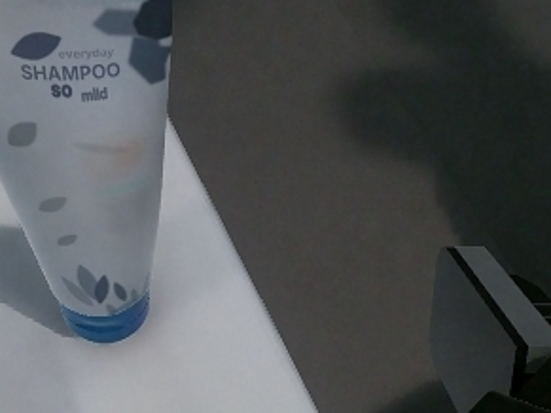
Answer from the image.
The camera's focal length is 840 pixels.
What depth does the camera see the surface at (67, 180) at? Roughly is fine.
The camera is 23 cm from the surface at (67, 180).
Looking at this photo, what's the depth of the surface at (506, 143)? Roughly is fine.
That's 138 cm.
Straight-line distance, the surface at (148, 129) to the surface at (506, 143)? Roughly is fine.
Somewhere around 123 cm.
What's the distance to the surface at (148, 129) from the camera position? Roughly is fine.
Roughly 22 cm from the viewpoint.
